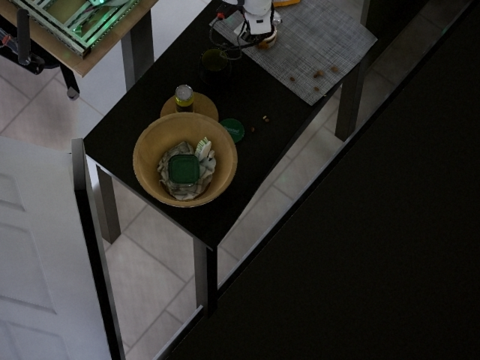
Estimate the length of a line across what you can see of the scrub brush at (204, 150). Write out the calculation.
Real size ≈ 6.0 cm
Edges: (198, 144), (212, 158)
Size in pixels = sqrt((212 - 198)^2 + (158 - 144)^2) = 20 px
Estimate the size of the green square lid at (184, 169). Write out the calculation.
Real size ≈ 9.5 cm
Edges: (168, 169), (200, 169)
Size in pixels = 200 - 168 = 32 px
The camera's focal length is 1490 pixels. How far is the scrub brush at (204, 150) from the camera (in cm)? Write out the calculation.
Depth = focal length * real size / size in pixels = 1490 * 6.0 / 20 = 447.0 cm
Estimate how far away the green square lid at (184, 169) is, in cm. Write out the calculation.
Depth = focal length * real size / size in pixels = 1490 * 9.5 / 32 = 442.3 cm
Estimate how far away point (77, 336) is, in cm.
428.3
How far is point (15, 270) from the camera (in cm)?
390.9
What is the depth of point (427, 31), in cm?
566.8
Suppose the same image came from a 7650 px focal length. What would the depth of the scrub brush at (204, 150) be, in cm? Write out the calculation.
Depth = focal length * real size / size in pixels = 7650 * 6.0 / 20 = 2295.0 cm
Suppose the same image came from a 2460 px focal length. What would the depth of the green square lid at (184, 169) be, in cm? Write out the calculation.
Depth = focal length * real size / size in pixels = 2460 * 9.5 / 32 = 730.3 cm
